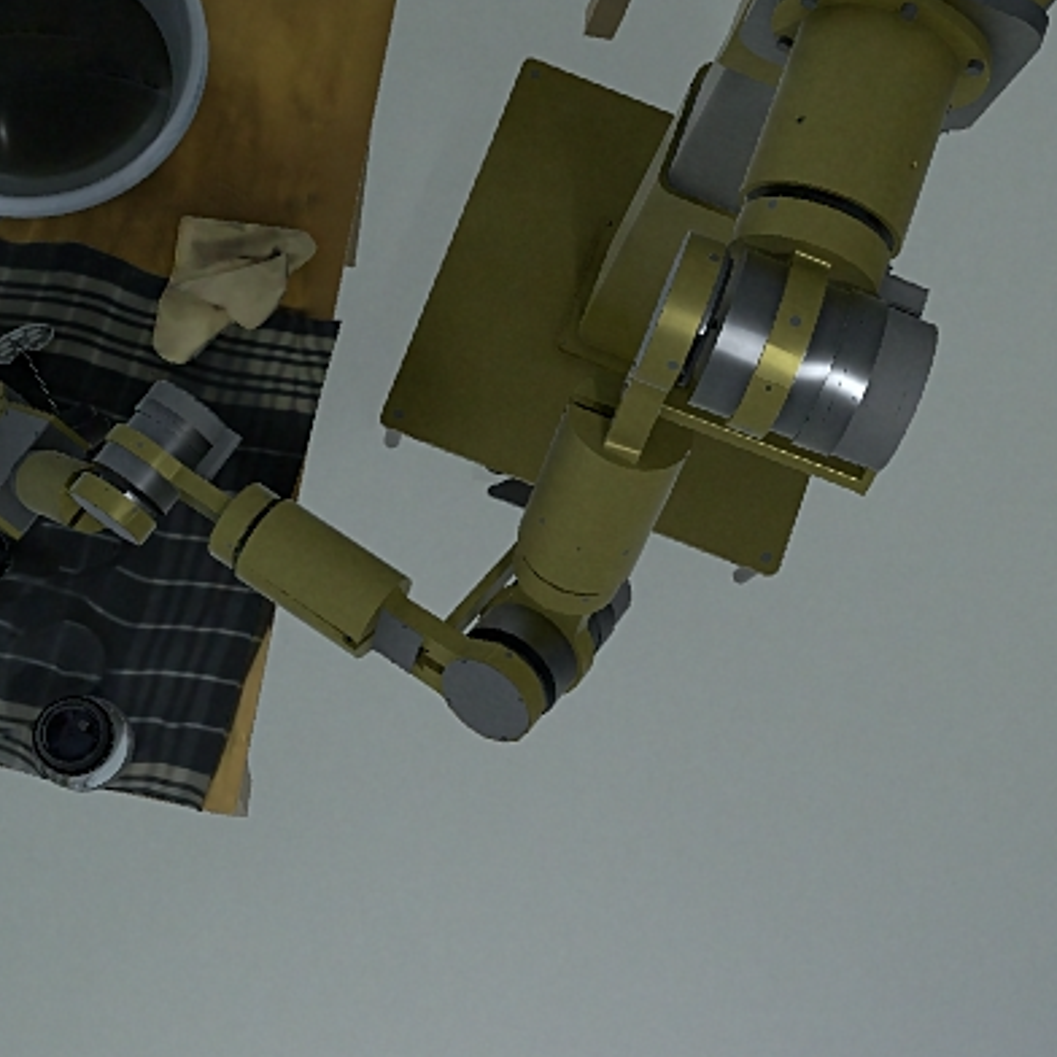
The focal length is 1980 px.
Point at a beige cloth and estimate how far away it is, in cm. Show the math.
Location: (200, 289)
Edge pixels: (170, 279), (277, 306)
Span in pixels = √((277 - 170)² + (306 - 279)²) = 110 px
Real span ≈ 10.3 cm
Distance = focal length × real span / span in pixels = 1980 × 10.3 / 110 = 185.4 cm
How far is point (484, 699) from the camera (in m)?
1.35
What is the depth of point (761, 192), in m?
1.18
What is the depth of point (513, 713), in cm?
134.0
